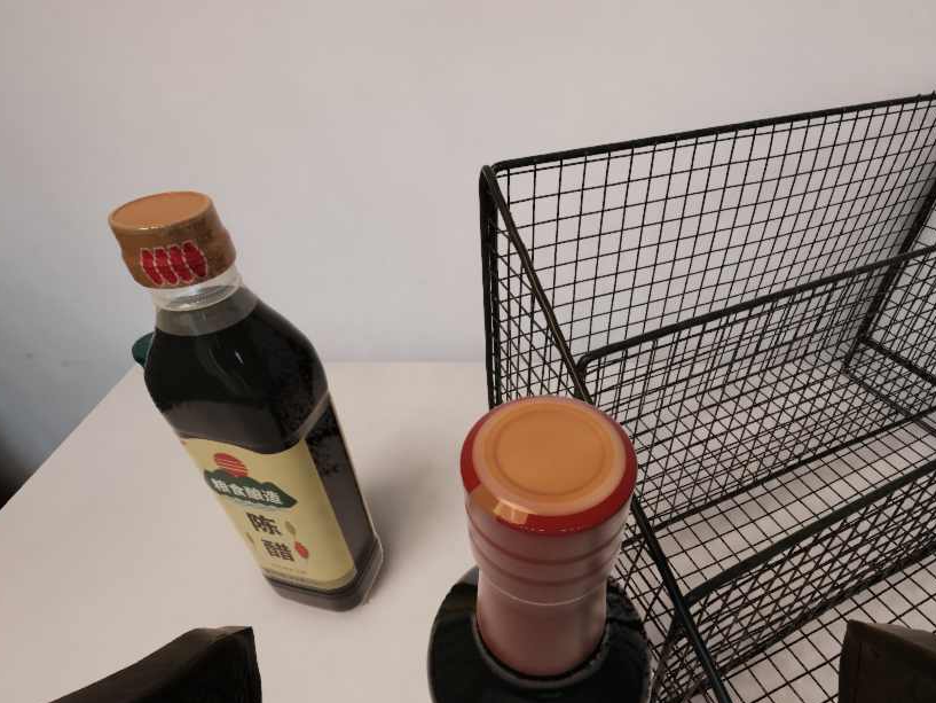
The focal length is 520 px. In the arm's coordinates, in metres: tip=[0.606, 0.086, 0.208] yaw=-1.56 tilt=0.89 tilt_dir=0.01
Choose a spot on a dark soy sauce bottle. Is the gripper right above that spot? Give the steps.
Dark soy sauce bottle: at (575, 467)
Where the gripper would land: below the picture
Gap right in the picture ≈ 0.005 m
Gap up in the picture ≈ 0.032 m
Picture right, in the arm's axes = (cos(yaw), sin(yaw)) = (cos(-1.56), sin(-1.56)) = (0.011, -1.000)
Picture up, in the arm's axes = (-sin(yaw), cos(yaw)) = (1.000, 0.011)
Move = gap right × picture right + gap up × picture up = 0.005 × (0.011, -1.000) + 0.032 × (1.000, 0.011) = (0.032, -0.005) m
Target = tip + move = (0.606, 0.086) + (0.032, -0.005) = (0.638, 0.081) m
Distance to move = √(0.032² + (-0.005)²) = 0.032 m
Lined up (within 0.02 m)? 0.032 ≥ 0.02, so no
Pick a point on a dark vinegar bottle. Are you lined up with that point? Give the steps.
Dark vinegar bottle: at (307, 510)
Where the gripper would land: below the picture
Gap right in the picture ≈ -0.105 m
Gap up in the picture ≈ 0.121 m
Picture right, in the arm's axes = (cos(yaw), sin(yaw)) = (cos(-1.56), sin(-1.56)) = (0.011, -1.000)
Picture up, in the arm's axes = (-sin(yaw), cos(yaw)) = (1.000, 0.011)
Move = gap right × picture right + gap up × picture up = -0.105 × (0.011, -1.000) + 0.121 × (1.000, 0.011) = (0.120, 0.106) m
Target = tip + move = (0.606, 0.086) + (0.120, 0.106) = (0.726, 0.192) m
Distance to move = √(0.120² + 0.106²) = 0.160 m
Lined up (within 0.02 m)? 0.160 ≥ 0.02, so no
